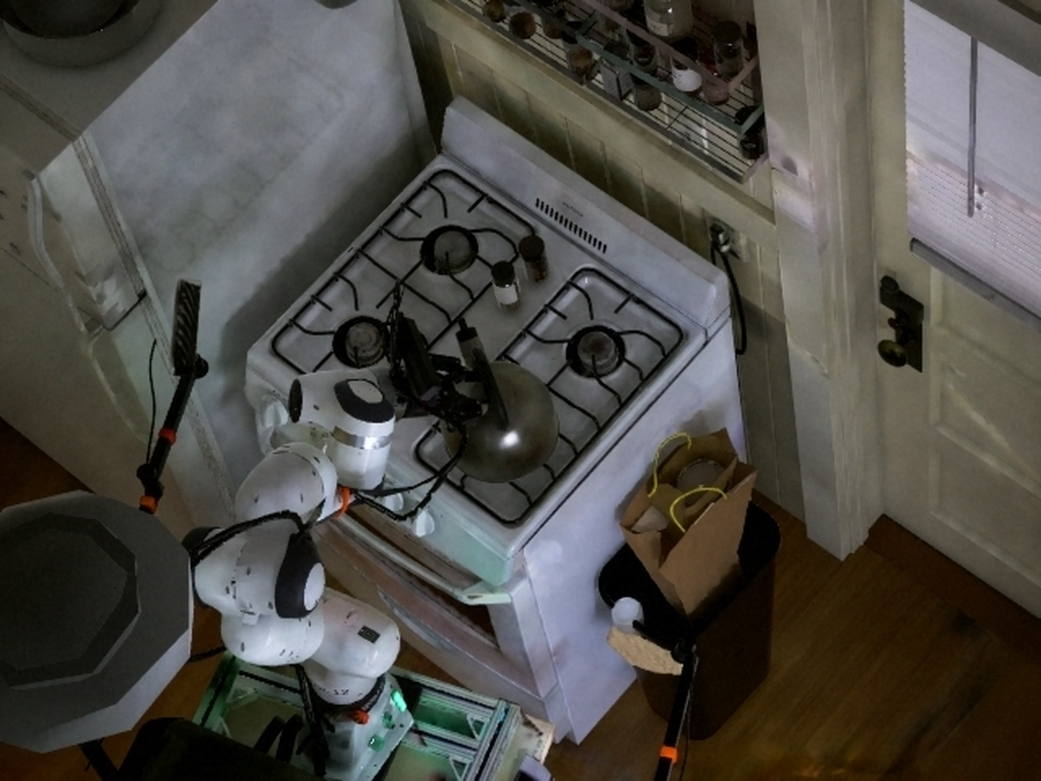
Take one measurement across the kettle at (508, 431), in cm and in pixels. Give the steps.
Physical span ≈ 19.7 cm
Endpoints: (504, 482), (514, 362)
Span in the image = √((514 − 504)² + (482 − 362)²) = 120 px
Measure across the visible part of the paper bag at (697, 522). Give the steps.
Physical span ≈ 23.8 cm
Endpoints: (642, 563), (754, 481)
Span in the image = √((754 − 642)² + (563 − 481)²) = 139 px
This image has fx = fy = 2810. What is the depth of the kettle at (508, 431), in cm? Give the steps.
Depth = focal length × physical span / span in the image = 2810 × 19.7 / 120 = 461.3 cm
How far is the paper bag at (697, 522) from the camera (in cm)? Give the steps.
Depth = focal length × physical span / span in the image = 2810 × 23.8 / 139 = 481.1 cm
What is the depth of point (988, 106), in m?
3.923
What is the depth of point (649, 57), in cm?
419.4
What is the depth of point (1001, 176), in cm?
405.1
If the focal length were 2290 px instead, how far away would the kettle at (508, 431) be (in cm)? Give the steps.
Depth = focal length × physical span / span in the image = 2290 × 19.7 / 120 = 375.9 cm
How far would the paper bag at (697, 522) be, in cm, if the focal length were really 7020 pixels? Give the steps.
Depth = focal length × physical span / span in the image = 7020 × 23.8 / 139 = 1202.0 cm
